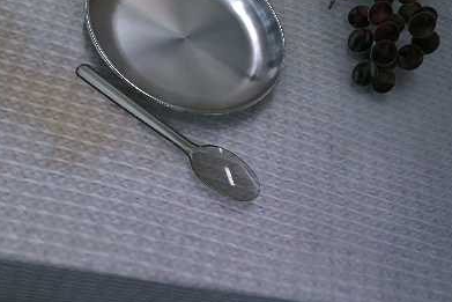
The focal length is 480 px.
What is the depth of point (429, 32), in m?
0.337
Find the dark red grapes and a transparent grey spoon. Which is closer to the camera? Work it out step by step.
Dark red grapes: at (410, 9), depth ≈ 38.5 cm
Transparent grey spoon: at (236, 183), depth ≈ 29.0 cm
Compare the depths: 29.0 < 38.5
Closer to the camera: transparent grey spoon
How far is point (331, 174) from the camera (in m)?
0.318
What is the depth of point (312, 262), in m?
0.288
